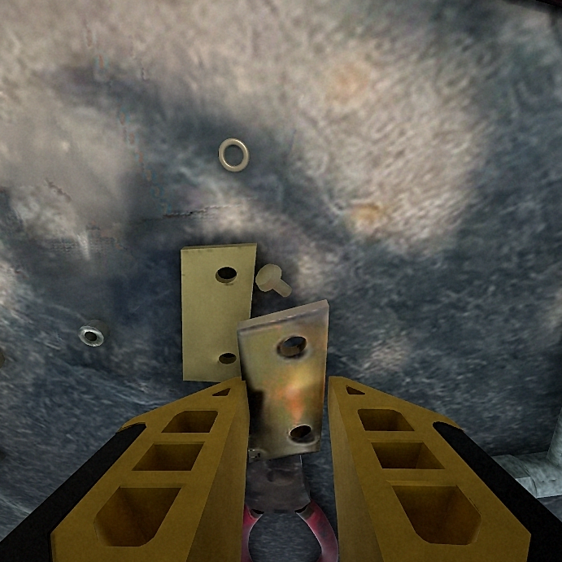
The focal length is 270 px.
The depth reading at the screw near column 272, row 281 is 93 mm.
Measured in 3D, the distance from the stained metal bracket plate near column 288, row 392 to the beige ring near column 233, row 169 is 75 mm.
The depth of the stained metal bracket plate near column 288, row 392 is 88 mm.
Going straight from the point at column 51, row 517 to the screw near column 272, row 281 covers 70 mm.
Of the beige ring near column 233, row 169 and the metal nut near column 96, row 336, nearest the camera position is the beige ring.
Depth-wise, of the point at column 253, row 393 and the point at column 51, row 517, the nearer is the point at column 51, row 517.
